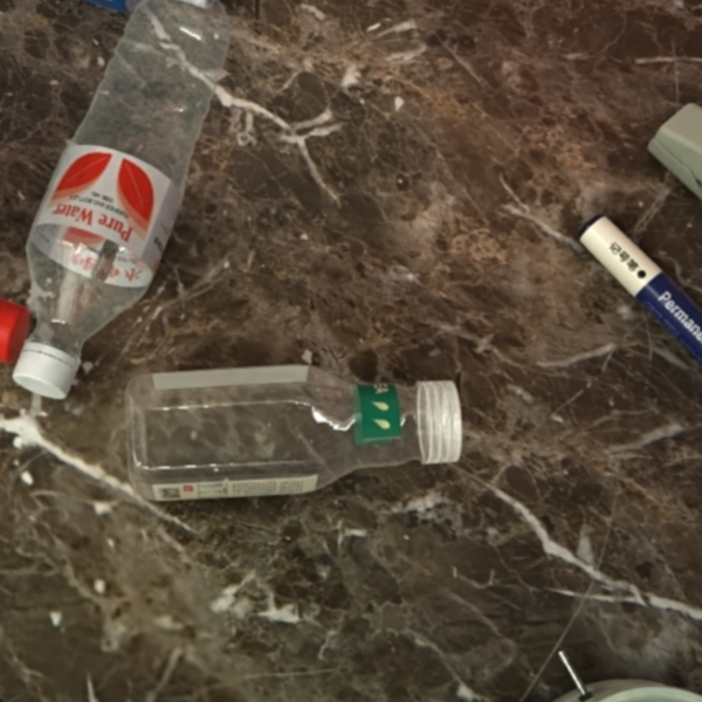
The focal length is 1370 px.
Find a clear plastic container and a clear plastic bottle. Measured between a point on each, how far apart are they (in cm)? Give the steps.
Clear plastic container: at (269, 435), depth ≈ 64.7 cm
Clear plastic bottle: at (125, 128), depth ≈ 68.8 cm
Offset in the image plane ≈ 16.8 cm
Depth offset = 68.8 - 64.7 = 4.1 cm
Distance = √(offset in the image plane² + depth offset²) = √(16.8² + 4.1²) = 17.3 cm
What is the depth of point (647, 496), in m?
0.690
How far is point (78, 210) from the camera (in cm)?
67.3
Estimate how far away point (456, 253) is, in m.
0.733
